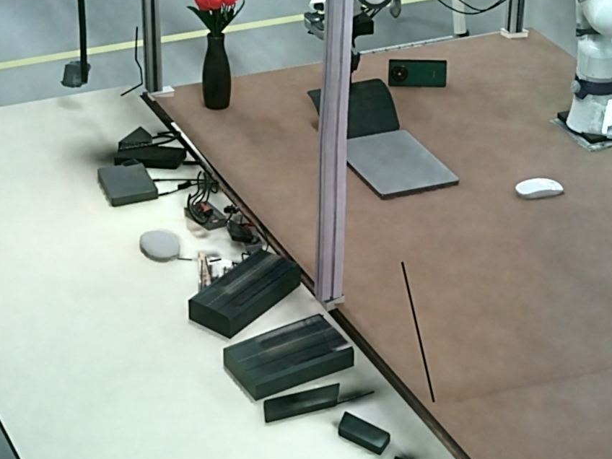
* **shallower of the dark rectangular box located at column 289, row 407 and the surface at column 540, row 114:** the dark rectangular box located at column 289, row 407
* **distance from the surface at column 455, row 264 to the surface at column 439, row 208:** 1 foot
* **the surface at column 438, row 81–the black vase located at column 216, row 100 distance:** 2 feet
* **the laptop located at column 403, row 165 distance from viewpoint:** 15 feet
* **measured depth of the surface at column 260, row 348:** 12 feet
